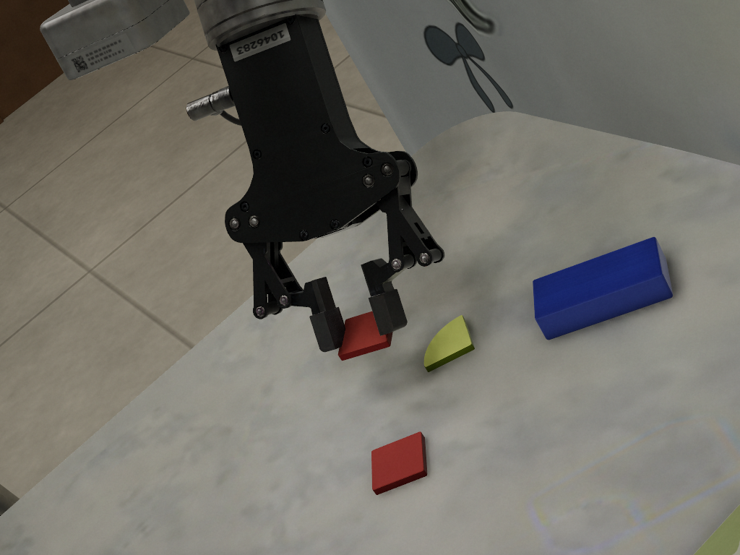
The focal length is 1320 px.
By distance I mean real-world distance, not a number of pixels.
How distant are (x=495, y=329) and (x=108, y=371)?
70.76 inches

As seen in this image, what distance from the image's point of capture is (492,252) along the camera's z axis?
2.252 ft

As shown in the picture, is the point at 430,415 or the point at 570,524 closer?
the point at 570,524

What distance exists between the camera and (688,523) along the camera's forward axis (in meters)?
0.491

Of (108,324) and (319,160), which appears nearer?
(319,160)

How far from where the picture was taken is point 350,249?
758 millimetres

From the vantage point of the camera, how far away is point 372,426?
62.6 cm

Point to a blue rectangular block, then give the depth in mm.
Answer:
(590, 298), 595 mm

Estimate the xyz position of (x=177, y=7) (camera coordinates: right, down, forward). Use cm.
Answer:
(-7.3, -10.2, 49.8)

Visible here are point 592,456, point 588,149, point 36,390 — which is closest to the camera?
point 592,456

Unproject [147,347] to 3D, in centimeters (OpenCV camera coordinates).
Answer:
(-39.7, 12.4, 234.8)

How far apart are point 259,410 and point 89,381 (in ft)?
5.703

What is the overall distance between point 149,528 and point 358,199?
199 mm

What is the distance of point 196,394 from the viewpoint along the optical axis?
72.1 cm

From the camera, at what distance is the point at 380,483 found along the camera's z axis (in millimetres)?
586

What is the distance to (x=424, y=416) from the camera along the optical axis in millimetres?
613

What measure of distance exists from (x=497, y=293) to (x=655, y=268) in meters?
0.094

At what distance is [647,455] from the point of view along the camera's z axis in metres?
0.527
